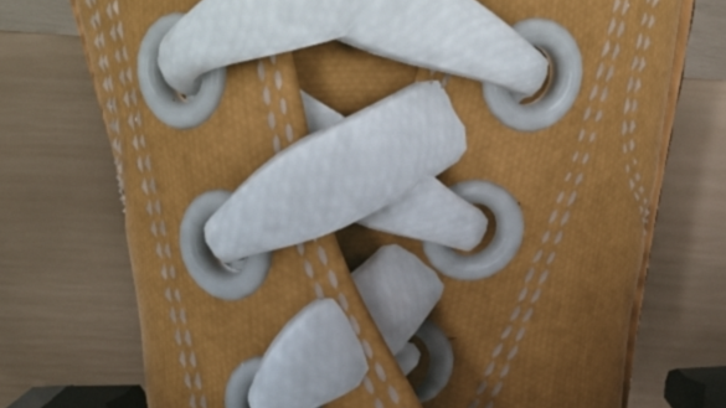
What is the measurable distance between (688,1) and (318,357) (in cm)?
6.2

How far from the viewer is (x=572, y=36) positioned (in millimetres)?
61

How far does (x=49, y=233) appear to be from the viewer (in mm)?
117

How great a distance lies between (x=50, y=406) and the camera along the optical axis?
0.269 ft

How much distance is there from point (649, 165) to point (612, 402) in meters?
0.032

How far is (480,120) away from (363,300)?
0.073ft

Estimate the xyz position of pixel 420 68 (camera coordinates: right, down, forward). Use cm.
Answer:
(0.6, -1.4, 5.9)

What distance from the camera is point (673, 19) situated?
69mm

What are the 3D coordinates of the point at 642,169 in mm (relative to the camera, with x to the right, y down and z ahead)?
(35, -4, 71)

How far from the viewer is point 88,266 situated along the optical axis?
0.386 feet

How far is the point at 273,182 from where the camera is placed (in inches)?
2.21

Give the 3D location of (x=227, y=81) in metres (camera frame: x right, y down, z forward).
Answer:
(-0.013, -0.012, 0.060)

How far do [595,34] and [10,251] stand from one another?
0.111 meters

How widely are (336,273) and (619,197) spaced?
36mm

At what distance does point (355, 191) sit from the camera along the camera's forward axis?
0.056m

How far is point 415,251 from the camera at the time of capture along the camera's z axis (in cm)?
6.5

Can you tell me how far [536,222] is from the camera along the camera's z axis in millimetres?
66
